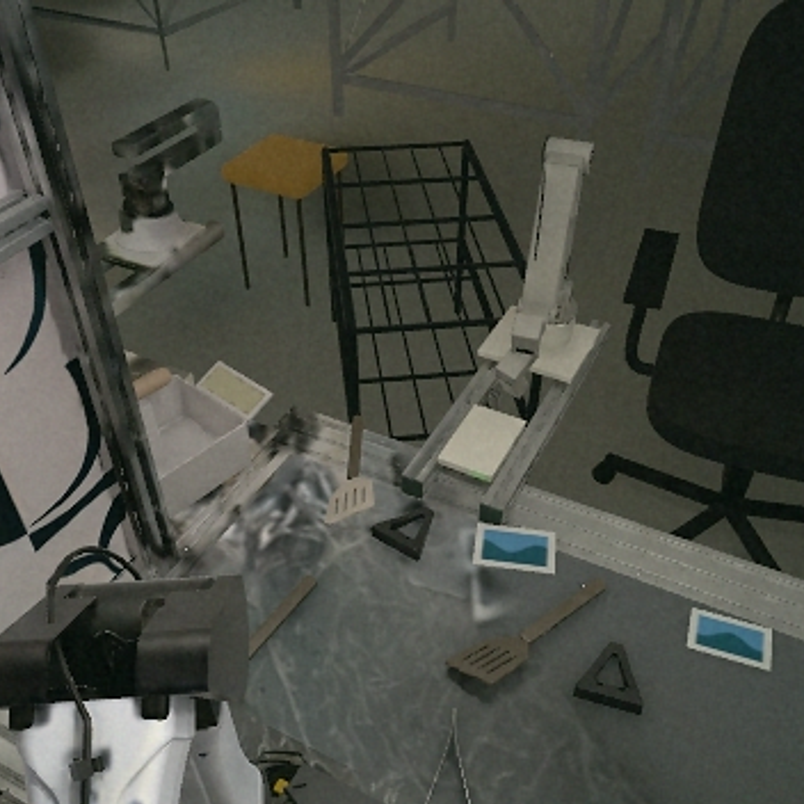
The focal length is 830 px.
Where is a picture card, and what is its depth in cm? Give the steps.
Location: (535, 558)
Opposite edges: (475, 543), (554, 553)
Apparent size = √((554 − 475)² + (553 − 543)²) = 80 px
True size ≈ 9.4 cm
Depth = focal length × true size ÷ apparent size = 830 × 9.4 ÷ 80 = 97.5 cm
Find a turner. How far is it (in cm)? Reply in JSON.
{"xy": [512, 647], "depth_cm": 87.2}
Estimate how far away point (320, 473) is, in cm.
108.6
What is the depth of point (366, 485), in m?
1.03
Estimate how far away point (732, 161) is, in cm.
167.4
